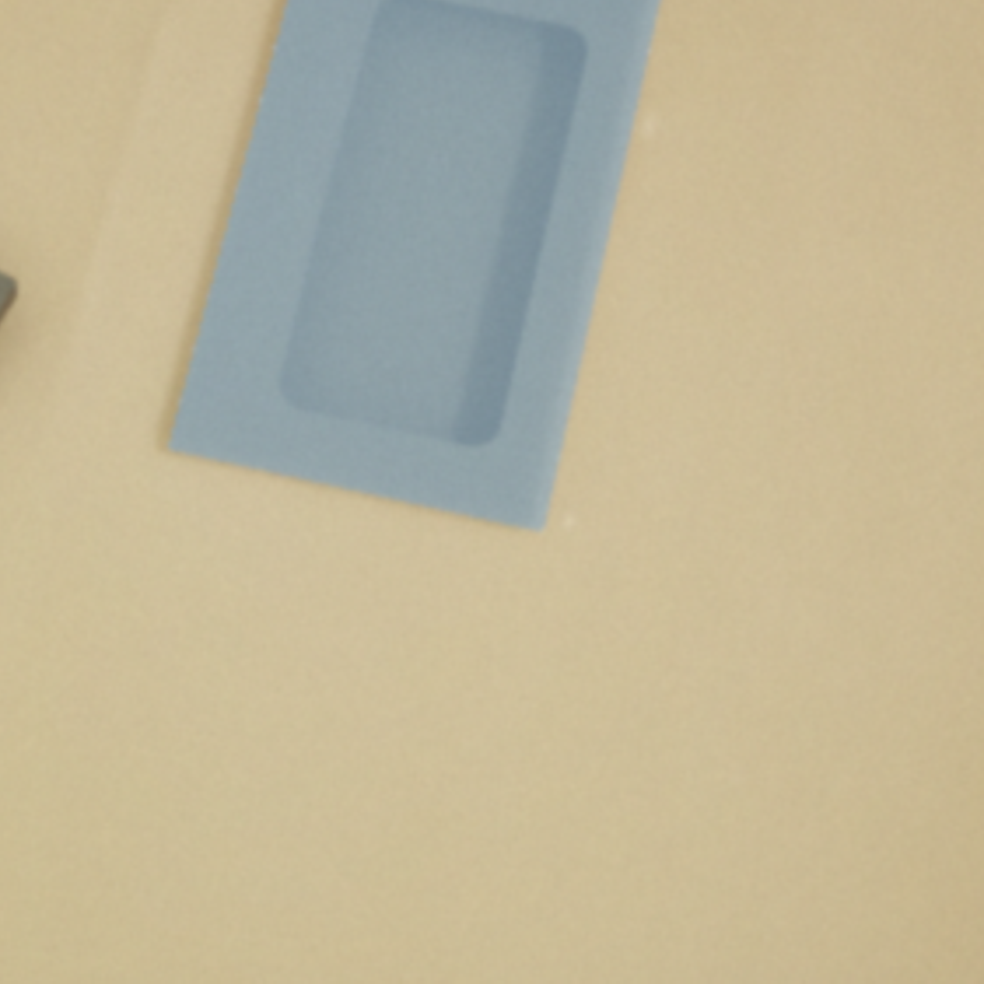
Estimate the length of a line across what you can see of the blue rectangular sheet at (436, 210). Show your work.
Physical size ≈ 5.2 cm
Edge pixels: (242, 168), (605, 248)
Size in the image = sqrt((605 - 242)^2 + (248 - 168)^2) = 372 px
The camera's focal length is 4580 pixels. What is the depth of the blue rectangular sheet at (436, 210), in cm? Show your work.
Distance from the camera = focal length * physical size / size in the image = 4580 * 5.2 / 372 = 64.0 cm
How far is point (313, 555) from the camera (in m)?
0.623
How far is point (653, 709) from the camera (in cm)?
61.2
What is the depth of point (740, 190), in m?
0.651
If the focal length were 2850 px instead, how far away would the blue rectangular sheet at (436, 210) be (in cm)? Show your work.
Distance from the camera = focal length * physical size / size in the image = 2850 * 5.2 / 372 = 39.8 cm
